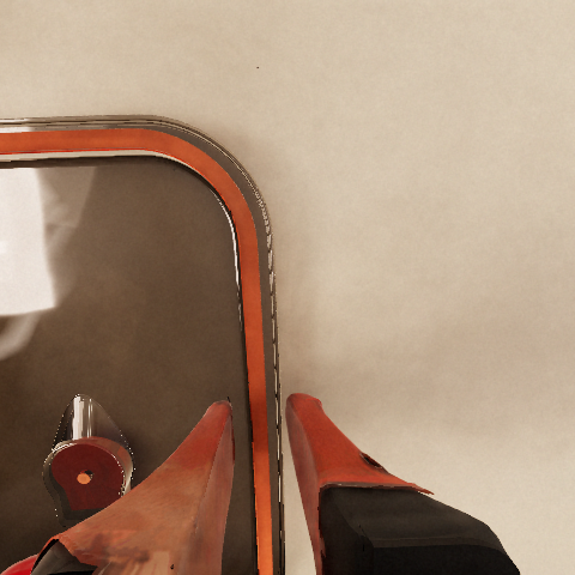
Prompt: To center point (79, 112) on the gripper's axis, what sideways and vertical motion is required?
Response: Left by 6.0 centimeters and up by 10.4 centimeters.

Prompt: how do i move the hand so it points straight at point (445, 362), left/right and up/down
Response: Right by 7.5 centimeters and up by 1.3 centimeters.

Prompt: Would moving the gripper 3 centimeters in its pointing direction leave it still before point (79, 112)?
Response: No.

